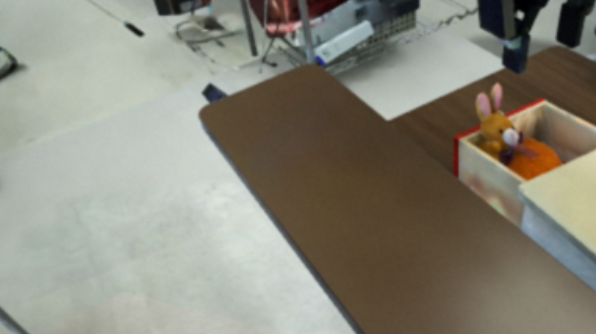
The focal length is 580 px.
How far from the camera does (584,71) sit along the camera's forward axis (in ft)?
2.581

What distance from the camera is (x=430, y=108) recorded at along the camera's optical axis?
77.1cm

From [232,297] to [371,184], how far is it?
41.38 inches

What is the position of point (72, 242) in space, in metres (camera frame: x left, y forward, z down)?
(0.657, 1.708, 0.223)

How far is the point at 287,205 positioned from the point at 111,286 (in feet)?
3.970

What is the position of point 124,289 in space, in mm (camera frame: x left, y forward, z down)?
(460, 1539, 327)

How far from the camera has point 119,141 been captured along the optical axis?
6.791ft

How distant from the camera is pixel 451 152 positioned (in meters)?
0.699

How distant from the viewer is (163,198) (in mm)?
1796

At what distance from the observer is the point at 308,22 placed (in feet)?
6.043

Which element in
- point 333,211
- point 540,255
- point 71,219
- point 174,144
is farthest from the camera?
point 174,144

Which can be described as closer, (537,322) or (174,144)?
(537,322)

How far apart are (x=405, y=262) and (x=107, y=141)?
1.831 meters

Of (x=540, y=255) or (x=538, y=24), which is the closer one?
(x=540, y=255)

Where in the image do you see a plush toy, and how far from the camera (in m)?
(512,142), 0.552 m

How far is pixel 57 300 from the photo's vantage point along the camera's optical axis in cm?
154.6

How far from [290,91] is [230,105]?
64 mm

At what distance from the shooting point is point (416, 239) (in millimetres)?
436
